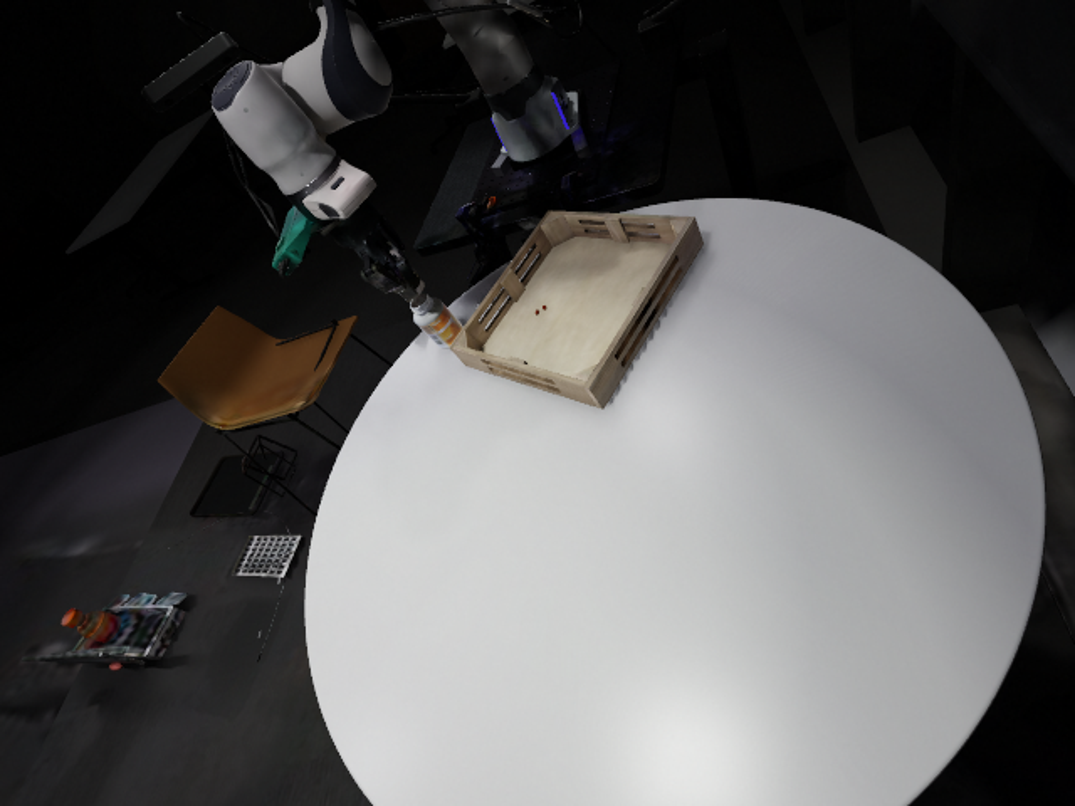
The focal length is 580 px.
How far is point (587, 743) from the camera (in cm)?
55.2
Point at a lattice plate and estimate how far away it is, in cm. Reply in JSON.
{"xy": [274, 551], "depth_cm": 247.6}
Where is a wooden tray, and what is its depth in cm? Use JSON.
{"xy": [617, 281], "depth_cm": 88.5}
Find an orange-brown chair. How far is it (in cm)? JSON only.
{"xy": [269, 380], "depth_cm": 194.9}
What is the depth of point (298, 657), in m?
2.131
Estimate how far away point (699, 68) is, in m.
1.316
